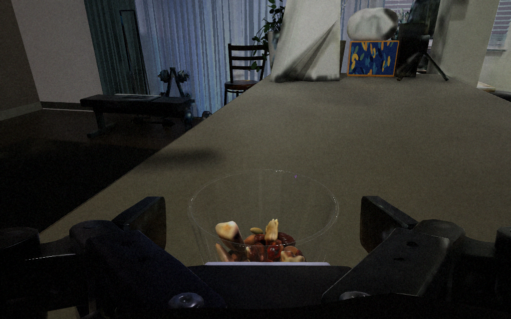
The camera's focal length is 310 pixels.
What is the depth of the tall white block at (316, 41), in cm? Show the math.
Real size ≈ 19.2 cm
Edge pixels: (277, 41), (340, 42)
Size in pixels = √((340 - 277)² + (42 - 41)²) = 63 px
Distance = focal length × real size / size in pixels = 310 × 19.2 / 63 = 94.5 cm
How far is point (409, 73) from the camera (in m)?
1.066
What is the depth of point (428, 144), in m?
0.458
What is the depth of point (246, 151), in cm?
44.5
